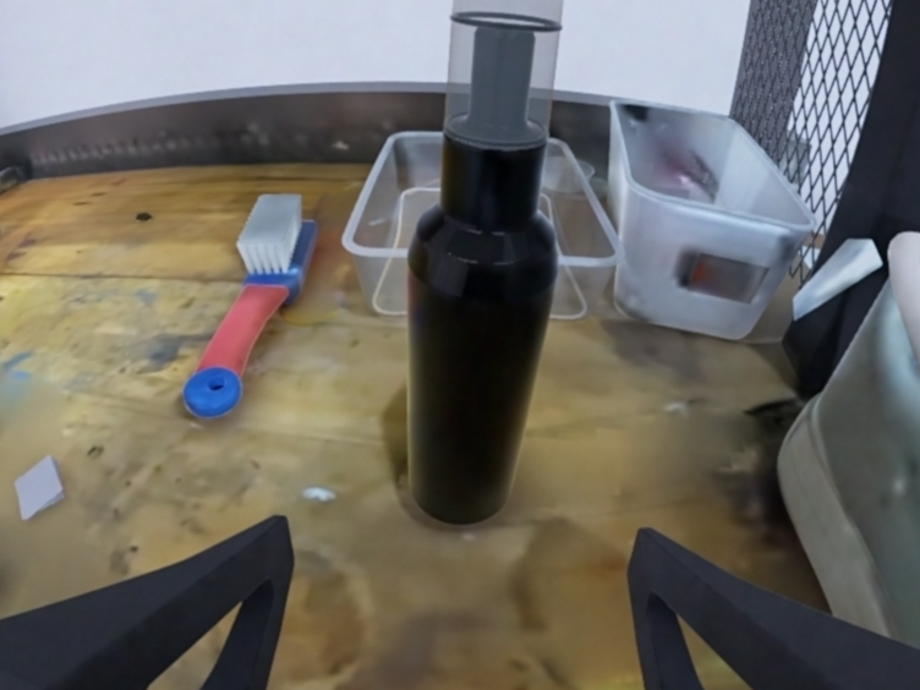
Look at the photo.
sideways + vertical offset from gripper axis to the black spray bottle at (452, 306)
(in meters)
0.003 metres to the left, 0.048 metres up

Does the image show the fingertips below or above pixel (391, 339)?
below

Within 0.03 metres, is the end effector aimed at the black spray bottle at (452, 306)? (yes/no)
no

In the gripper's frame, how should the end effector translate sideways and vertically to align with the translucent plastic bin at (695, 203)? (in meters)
0.092 metres to the right, 0.066 metres up

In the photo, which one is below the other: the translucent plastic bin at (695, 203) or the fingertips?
the fingertips

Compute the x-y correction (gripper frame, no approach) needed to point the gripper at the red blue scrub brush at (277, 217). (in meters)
0.102 metres to the left, 0.052 metres up

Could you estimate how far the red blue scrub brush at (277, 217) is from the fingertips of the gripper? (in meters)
about 0.222 metres

